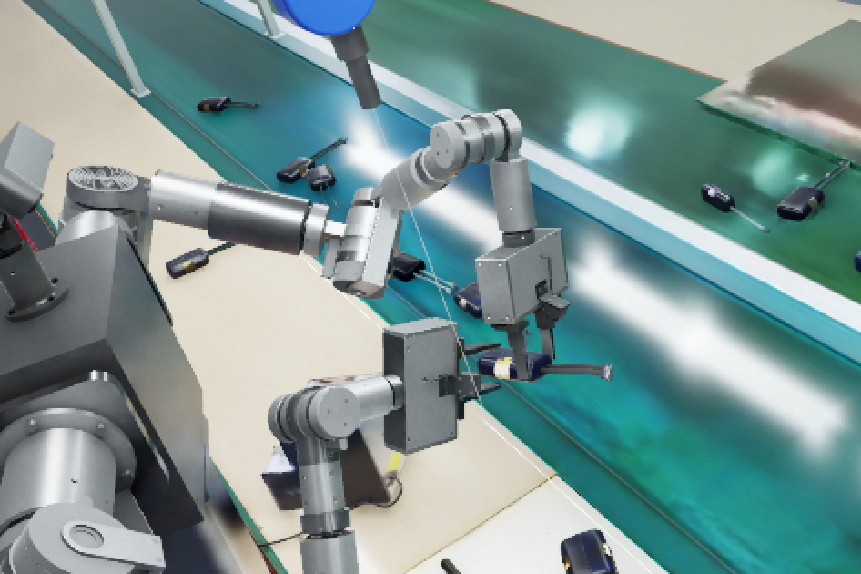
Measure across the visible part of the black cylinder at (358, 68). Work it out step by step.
Actual size ~ 6.1 cm
Edge pixels: (345, 32), (374, 110)
Size in pixels = sqrt((374 - 345)**2 + (110 - 32)**2) = 83 px
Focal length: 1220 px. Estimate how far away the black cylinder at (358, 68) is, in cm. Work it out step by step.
Depth = focal length * actual size / size in pixels = 1220 * 6.1 / 83 = 89.7 cm
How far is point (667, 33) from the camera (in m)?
3.178
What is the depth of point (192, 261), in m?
2.635
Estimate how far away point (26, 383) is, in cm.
122.3
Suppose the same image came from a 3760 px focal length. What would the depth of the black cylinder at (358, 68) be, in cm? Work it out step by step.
Depth = focal length * actual size / size in pixels = 3760 * 6.1 / 83 = 276.3 cm
